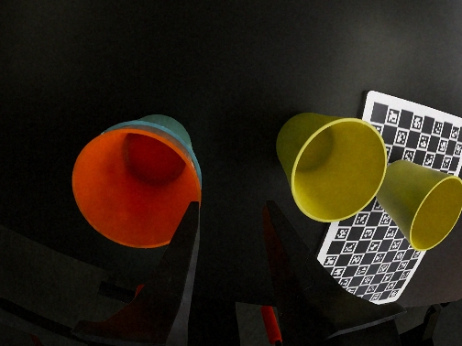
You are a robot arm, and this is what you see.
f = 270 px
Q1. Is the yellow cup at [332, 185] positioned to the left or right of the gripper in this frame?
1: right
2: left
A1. 1

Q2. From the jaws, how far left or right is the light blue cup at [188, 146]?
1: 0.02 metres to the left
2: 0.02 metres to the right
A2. 1

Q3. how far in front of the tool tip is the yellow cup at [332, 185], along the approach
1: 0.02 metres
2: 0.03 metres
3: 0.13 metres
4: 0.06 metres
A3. 4

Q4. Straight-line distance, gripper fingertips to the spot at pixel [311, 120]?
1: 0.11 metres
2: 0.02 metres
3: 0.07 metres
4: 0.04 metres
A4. 1

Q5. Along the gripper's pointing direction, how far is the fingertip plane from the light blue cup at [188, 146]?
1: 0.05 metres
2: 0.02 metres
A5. 1

